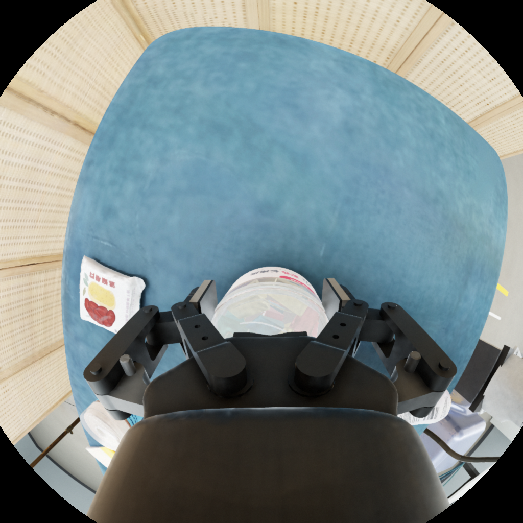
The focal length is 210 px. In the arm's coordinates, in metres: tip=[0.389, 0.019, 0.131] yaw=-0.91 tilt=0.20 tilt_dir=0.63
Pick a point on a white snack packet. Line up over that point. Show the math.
White snack packet: at (111, 294)
Where the gripper would land: (269, 280)
Gap right in the picture ≈ -0.179 m
Gap up in the picture ≈ -0.019 m
Picture right, in the arm's axes = (cos(yaw), sin(yaw)) = (cos(-0.91), sin(-0.91)) = (0.614, -0.790)
Picture up, in the arm's axes = (-sin(yaw), cos(yaw)) = (0.790, 0.614)
Move = gap right × picture right + gap up × picture up = -0.179 × (0.614, -0.790) + (-0.019) × (0.790, 0.614) = (-0.125, 0.130) m
Target = tip + move = (0.389, 0.019) + (-0.125, 0.130) = (0.264, 0.149) m
Distance to move = √((-0.125)² + 0.130²) = 0.180 m
Lined up before the move (within 0.02 m)? 0.180 ≥ 0.02, so no
